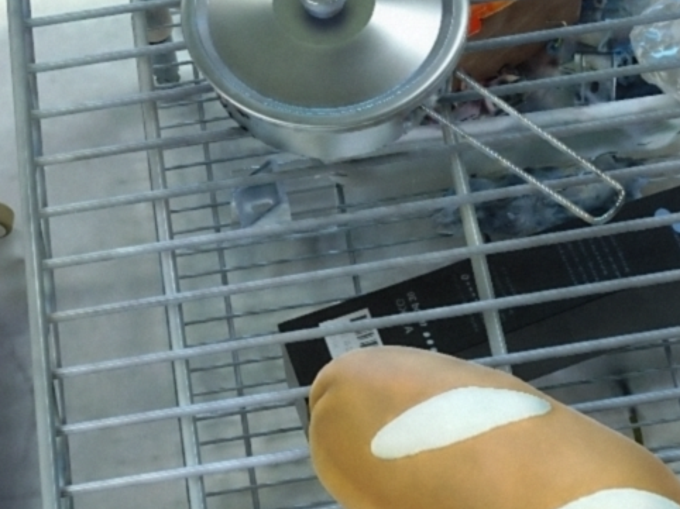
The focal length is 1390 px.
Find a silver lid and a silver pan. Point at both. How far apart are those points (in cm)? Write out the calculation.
Silver lid: pixel (295, 2), depth ≈ 47.4 cm
Silver pan: pixel (359, 138), depth ≈ 46.8 cm
Offset across the image ≈ 5.2 cm
Depth offset = 47.4 − 46.8 = 0.6 cm
Distance = √(offset across the image² + depth offset²) = √(5.2² + 0.6²) = 5.2 cm
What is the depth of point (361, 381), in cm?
40.2
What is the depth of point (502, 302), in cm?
46.0
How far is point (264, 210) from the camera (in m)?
1.130
